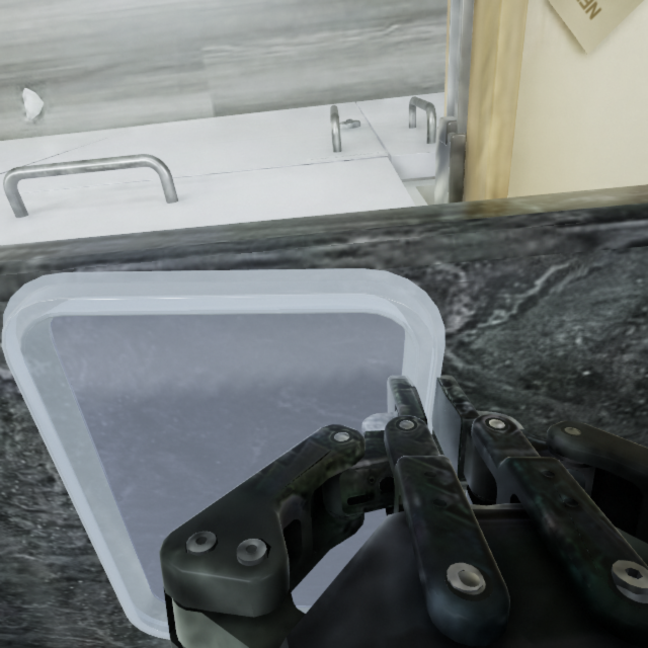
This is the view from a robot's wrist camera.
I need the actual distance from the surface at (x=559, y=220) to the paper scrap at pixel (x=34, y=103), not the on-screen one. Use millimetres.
1100
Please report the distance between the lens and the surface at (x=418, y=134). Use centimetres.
43
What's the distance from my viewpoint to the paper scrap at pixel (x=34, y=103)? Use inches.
36
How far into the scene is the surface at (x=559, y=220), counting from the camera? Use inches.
7
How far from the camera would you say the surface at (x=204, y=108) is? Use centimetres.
94
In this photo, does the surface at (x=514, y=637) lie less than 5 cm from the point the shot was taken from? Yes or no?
no
